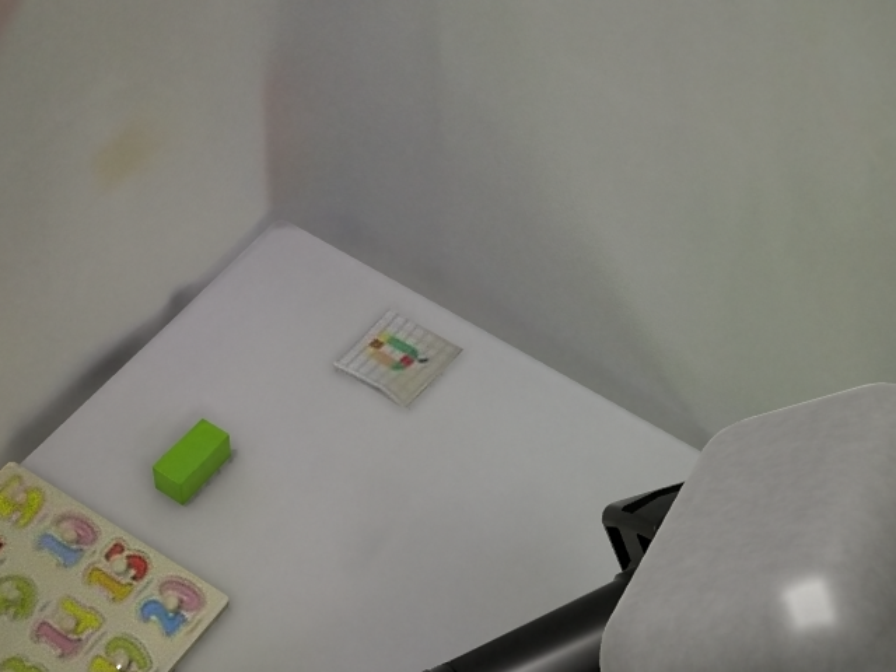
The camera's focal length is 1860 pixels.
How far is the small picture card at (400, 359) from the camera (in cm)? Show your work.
Actual size: about 7.5 cm
Opposite edges: (362, 336), (433, 379)
Apparent size = sqrt((433 - 362)^2 + (379 - 336)^2) = 83 px
Distance from the camera = focal length * actual size / apparent size = 1860 * 7.5 / 83 = 168.1 cm
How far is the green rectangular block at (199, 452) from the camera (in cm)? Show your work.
Actual size: about 7.0 cm
Opposite edges: (161, 491), (223, 429)
Apparent size = sqrt((223 - 161)^2 + (491 - 429)^2) = 88 px
Distance from the camera = focal length * actual size / apparent size = 1860 * 7.0 / 88 = 148.0 cm
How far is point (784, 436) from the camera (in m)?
0.670
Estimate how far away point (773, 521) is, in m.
0.619
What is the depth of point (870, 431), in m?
0.644
